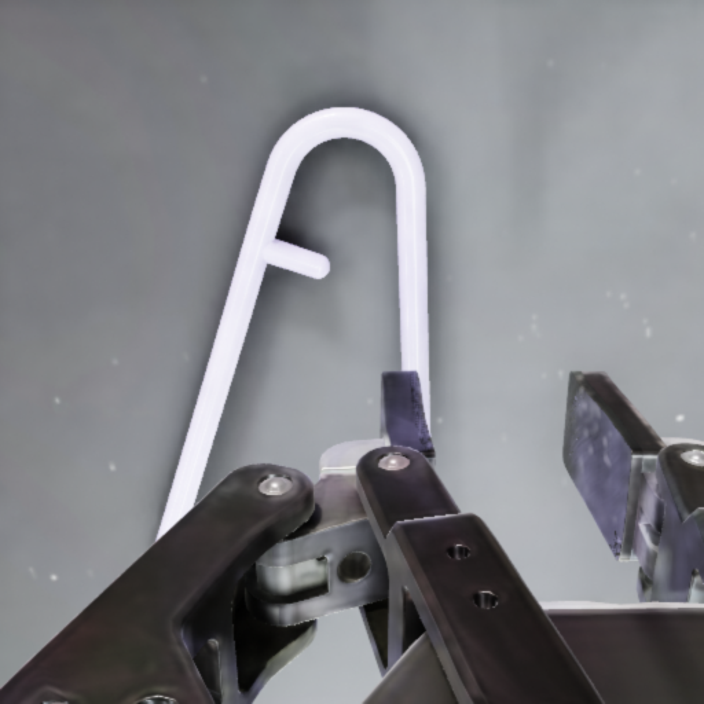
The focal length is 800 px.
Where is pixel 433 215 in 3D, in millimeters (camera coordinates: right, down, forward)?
(20, -33, 195)

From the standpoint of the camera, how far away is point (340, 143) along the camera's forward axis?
0.188m

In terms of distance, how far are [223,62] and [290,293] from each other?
0.056 metres

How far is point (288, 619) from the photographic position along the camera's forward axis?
4.71 inches

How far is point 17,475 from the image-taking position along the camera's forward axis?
216mm

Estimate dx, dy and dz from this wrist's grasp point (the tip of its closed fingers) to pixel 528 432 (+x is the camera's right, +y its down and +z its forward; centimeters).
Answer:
(1.9, 0.8, 4.5)

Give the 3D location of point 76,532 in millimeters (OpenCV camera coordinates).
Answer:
(-77, 50, 223)

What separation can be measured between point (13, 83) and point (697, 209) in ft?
0.539

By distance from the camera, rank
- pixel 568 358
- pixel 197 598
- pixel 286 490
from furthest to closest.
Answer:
pixel 568 358 → pixel 286 490 → pixel 197 598

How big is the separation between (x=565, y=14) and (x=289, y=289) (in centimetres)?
9.0

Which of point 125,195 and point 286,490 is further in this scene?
point 125,195

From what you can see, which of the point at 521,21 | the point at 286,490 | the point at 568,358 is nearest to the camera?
the point at 286,490

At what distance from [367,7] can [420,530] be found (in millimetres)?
127

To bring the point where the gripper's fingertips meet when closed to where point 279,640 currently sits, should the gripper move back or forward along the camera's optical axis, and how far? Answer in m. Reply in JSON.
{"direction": "back", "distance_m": 0.051}

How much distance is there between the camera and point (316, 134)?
181 mm

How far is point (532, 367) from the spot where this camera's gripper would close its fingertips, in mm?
44

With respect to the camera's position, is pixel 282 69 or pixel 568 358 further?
pixel 568 358

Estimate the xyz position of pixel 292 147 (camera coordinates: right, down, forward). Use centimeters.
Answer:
(-1.4, -4.6, 18.2)

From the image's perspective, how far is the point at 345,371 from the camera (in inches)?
8.20

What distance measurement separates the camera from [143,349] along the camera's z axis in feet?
0.671

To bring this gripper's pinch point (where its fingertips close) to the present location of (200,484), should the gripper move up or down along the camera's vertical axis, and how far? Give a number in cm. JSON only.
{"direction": "down", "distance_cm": 2.3}

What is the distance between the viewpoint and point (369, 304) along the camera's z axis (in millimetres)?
202

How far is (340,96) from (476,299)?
2.35 inches

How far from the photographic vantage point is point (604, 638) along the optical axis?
90 mm

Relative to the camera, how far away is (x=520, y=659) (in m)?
0.078

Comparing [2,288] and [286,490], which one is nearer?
[286,490]

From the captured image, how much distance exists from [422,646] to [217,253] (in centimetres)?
12.7
